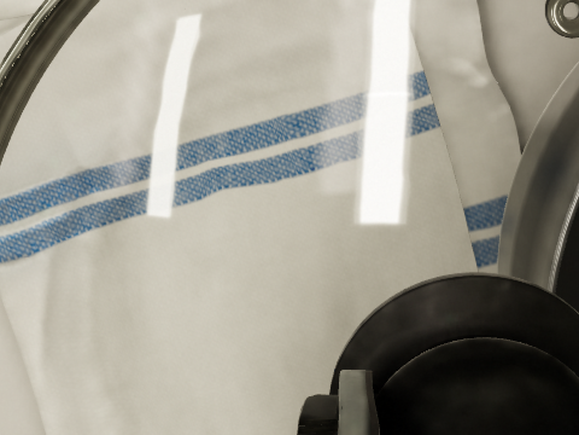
The actual distance between the point at (473, 416) and the point at (507, 286) is close to 3 cm.
The estimated depth of the point at (473, 416) from the camera is 14 cm.
Along the camera's viewing axis, the point at (467, 290) is 16 cm out.
The Euclidean distance from the point at (350, 352) to the point at (467, 290) measures 3 cm.
Relative to the camera, the point at (507, 286) sits at a depth of 16 cm.
